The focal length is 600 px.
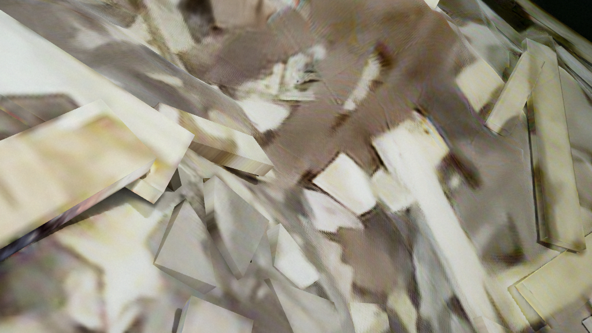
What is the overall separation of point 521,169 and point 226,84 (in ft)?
1.832

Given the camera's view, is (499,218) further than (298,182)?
Yes

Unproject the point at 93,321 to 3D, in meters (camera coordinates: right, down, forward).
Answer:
(-0.107, 0.082, 0.319)

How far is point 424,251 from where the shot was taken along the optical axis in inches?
36.58

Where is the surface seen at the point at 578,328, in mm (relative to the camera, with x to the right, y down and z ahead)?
(482, 276, 1030)

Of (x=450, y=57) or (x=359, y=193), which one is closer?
(x=359, y=193)

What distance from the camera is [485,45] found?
142.4 cm

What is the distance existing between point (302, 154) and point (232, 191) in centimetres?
40.0

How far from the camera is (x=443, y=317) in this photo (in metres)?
0.914

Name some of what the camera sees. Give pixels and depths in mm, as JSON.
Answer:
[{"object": "loose scrap slat", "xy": [100, 164], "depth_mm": 342}]

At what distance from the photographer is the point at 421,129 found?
1079 mm

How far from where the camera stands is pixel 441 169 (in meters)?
1.022

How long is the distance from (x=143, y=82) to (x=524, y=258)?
2.335 ft

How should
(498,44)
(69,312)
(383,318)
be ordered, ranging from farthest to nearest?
1. (498,44)
2. (383,318)
3. (69,312)

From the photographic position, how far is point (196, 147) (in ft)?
2.009

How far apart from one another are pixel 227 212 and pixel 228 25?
0.589 m

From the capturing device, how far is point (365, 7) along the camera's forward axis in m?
1.018

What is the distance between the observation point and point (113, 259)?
1.201ft
